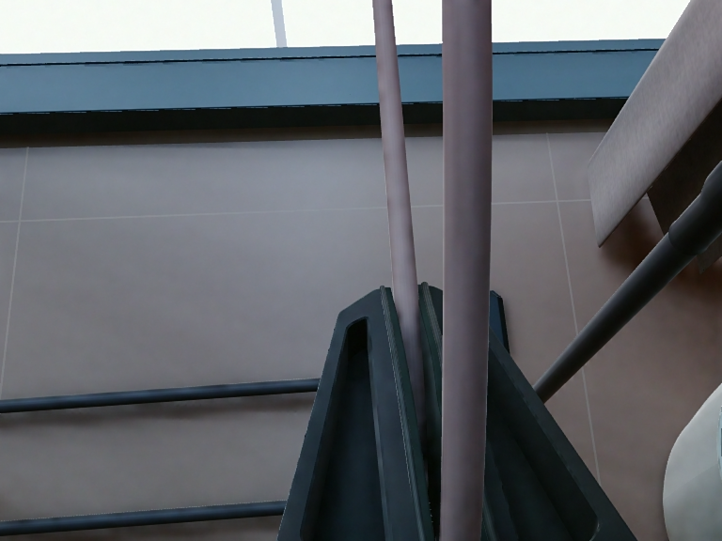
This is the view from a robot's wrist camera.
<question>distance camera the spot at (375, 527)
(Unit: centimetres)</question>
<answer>9 cm</answer>
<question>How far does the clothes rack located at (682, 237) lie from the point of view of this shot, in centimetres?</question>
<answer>46 cm</answer>
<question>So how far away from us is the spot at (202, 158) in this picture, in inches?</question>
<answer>47 in</answer>
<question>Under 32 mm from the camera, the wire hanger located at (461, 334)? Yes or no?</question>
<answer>no</answer>
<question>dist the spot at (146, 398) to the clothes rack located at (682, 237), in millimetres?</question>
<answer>752 mm</answer>
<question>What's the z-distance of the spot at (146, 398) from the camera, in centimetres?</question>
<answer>103 cm</answer>
